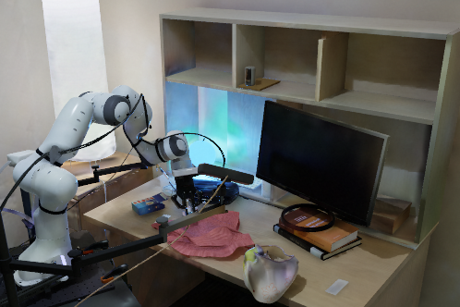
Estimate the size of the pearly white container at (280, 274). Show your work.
Real size ≈ 17.6 cm
Edge pixels: (243, 257), (289, 286)
Size in the image = √((289 − 243)² + (286 − 257)²) = 54 px
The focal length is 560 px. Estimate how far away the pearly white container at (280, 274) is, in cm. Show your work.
Depth = focal length × real size / size in the image = 560 × 17.6 / 54 = 182.5 cm
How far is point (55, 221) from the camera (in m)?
1.825
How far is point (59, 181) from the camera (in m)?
1.718
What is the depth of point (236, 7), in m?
2.503
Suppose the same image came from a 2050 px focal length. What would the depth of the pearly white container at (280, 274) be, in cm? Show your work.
Depth = focal length × real size / size in the image = 2050 × 17.6 / 54 = 668.1 cm
